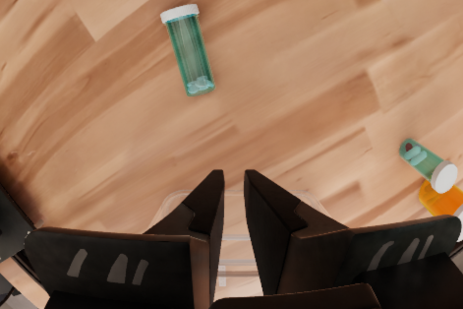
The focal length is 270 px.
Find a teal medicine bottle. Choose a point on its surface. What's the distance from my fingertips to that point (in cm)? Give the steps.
Where the fingertips would meet: at (233, 183), depth: about 11.1 cm
Teal medicine bottle: at (196, 81), depth: about 18.1 cm
Ahead = object depth - fingertip depth = 18.1 - 11.1 = 7.0 cm
Right of the fingertips: about -1.8 cm
Down from the fingertips: about -6.0 cm
Distance = sqrt(ahead^2 + right^2 + down^2) = sqrt(7.0^2 + (-1.8)^2 + (-6.0)^2) = 9.4 cm
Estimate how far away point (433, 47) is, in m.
0.174
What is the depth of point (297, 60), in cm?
19.2
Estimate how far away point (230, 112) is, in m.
0.212
